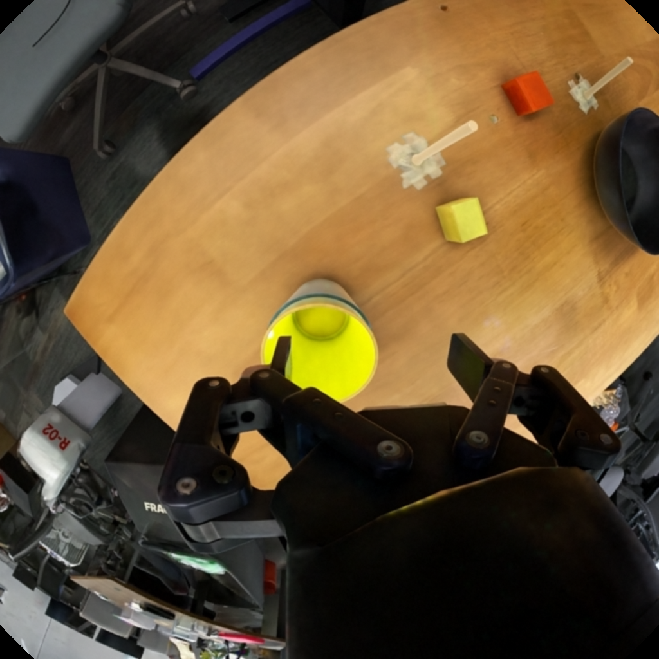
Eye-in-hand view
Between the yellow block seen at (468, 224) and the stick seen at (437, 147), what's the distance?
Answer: About 7.5cm
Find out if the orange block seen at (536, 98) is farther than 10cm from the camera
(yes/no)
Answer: Yes
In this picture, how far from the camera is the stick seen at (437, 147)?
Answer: About 18.8cm
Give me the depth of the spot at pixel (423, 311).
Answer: About 29.5cm
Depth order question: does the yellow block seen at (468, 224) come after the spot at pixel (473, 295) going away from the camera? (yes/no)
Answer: No
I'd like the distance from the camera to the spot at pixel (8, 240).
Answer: About 51.1cm
